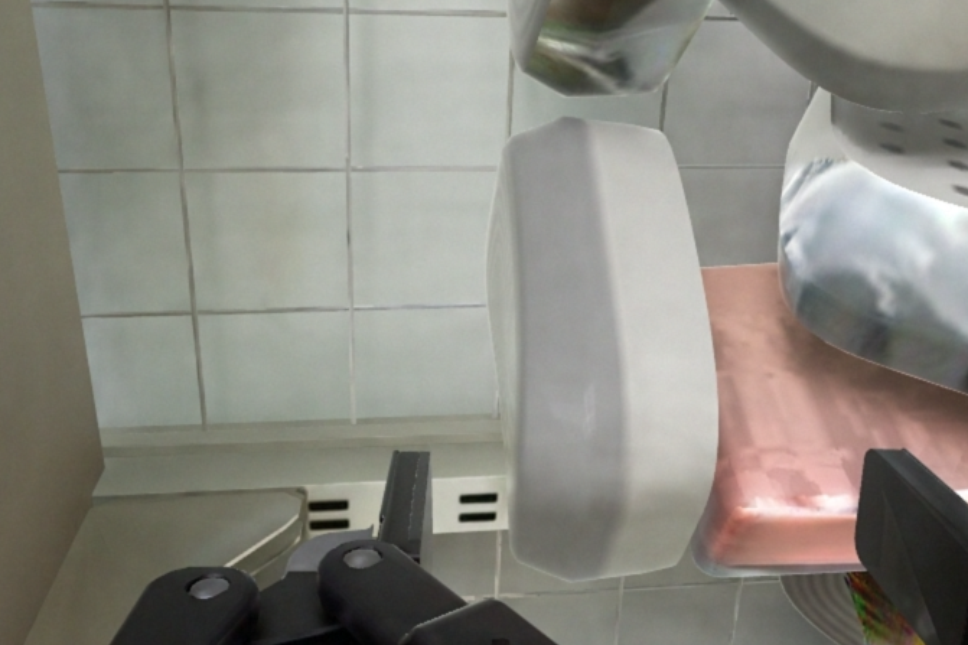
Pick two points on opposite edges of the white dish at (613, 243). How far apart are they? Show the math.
Actual size ~ 12.8 cm
Opposite edges: (579, 118), (624, 575)
Size in the image = sqrt((624 - 579)**2 + (575 - 118)**2) = 459 px
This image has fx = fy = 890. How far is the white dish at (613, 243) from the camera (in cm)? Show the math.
Distance from the camera = focal length * actual size / size in the image = 890 * 12.8 / 459 = 24.8 cm
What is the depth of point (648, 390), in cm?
20.1
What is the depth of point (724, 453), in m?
0.235
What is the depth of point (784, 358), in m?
0.259
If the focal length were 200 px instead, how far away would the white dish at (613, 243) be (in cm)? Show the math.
Distance from the camera = focal length * actual size / size in the image = 200 * 12.8 / 459 = 5.6 cm
